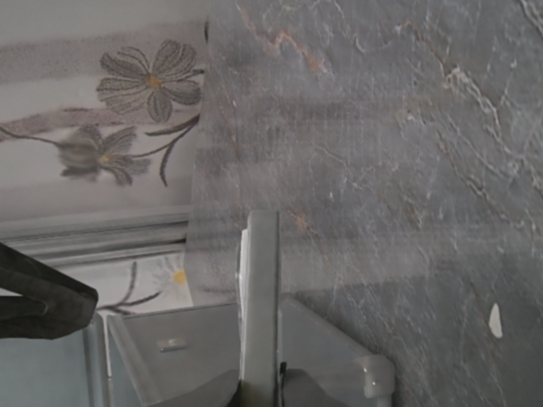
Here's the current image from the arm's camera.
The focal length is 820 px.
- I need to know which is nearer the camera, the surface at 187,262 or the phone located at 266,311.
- The phone located at 266,311 is closest.
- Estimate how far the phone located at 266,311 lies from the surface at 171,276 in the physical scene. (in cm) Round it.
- I get 79 centimeters.
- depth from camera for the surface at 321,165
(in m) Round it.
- Its depth is about 0.46 meters.
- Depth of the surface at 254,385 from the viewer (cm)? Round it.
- Estimated at 16 centimeters.
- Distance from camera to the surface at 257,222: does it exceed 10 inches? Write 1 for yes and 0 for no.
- 0
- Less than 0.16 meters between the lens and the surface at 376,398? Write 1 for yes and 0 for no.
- 0
